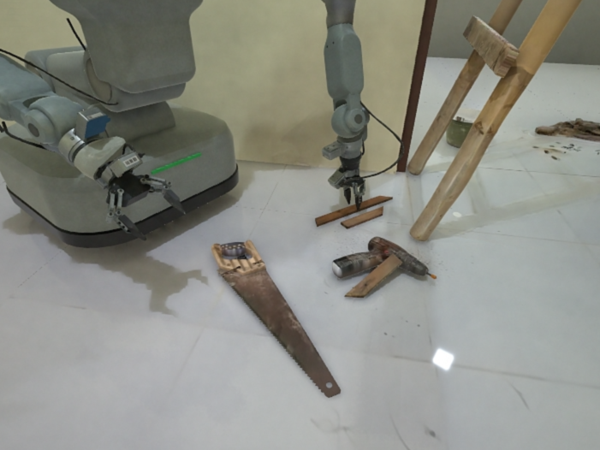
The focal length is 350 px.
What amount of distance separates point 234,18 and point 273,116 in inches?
14.27

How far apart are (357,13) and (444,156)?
0.75 m

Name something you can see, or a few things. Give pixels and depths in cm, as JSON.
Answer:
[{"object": "cordless drill", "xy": [340, 267], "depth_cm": 90.3}, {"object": "light brown wood offcut", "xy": [391, 261], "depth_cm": 91.9}, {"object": "long wooden pole", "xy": [515, 79], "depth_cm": 79.2}, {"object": "short brown wood strip", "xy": [352, 222], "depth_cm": 112.8}, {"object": "hand saw", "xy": [266, 297], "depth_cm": 86.3}]

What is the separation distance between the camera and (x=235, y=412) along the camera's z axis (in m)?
0.65

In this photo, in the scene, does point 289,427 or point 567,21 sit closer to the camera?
point 289,427

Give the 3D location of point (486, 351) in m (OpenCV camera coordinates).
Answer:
(0.397, 0.268, 0.748)

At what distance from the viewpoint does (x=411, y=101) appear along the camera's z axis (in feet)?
4.23

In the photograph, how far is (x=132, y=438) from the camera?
2.010 ft

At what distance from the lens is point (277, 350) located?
75.3 centimetres

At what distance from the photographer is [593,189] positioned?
1.34 meters

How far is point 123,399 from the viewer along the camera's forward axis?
26.28 inches

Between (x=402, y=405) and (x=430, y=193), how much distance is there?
0.84 meters

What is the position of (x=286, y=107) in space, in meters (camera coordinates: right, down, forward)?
(-0.052, -0.460, 1.375)

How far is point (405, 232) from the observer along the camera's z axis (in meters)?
1.10

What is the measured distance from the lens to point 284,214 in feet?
3.89

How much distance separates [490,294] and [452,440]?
1.319 ft

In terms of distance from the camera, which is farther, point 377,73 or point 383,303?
point 377,73

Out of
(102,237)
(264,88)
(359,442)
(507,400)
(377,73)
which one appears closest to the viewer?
(359,442)
